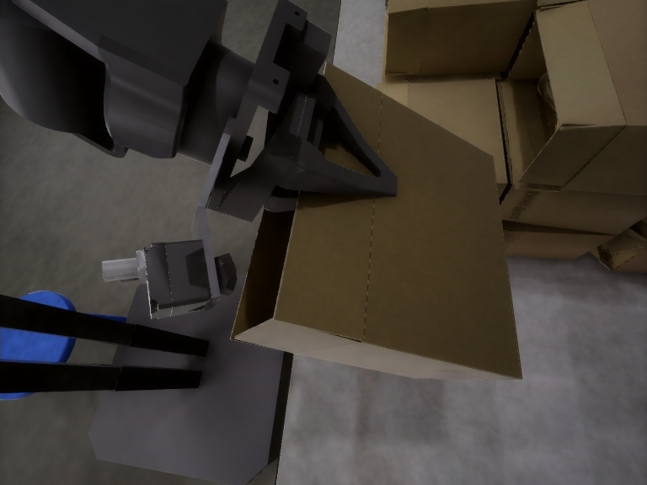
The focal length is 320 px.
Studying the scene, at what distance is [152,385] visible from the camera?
0.810 metres

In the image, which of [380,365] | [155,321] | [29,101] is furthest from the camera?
[155,321]

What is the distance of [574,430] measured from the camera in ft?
1.400

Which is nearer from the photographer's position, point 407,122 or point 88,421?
point 407,122

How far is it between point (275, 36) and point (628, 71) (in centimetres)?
34.8

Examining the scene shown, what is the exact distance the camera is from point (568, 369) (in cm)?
45.5

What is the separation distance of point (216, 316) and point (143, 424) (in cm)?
38.5

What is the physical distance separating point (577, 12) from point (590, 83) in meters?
0.103

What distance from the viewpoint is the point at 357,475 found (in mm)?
447

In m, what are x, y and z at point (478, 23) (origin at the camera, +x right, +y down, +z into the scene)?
(0.185, -0.261, 0.380)

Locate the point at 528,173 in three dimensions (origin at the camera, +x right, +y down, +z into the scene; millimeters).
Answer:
(226, -76, 351)

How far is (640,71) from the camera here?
0.949 ft

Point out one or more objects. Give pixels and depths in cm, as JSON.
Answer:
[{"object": "brown cardboard box", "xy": [368, 270], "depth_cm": 17.0}]

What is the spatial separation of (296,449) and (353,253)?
1.411 ft

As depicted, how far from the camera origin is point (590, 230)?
42.8 cm

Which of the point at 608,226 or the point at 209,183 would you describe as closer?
the point at 209,183

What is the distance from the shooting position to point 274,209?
7.10 inches

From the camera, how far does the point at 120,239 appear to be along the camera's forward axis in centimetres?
160.8
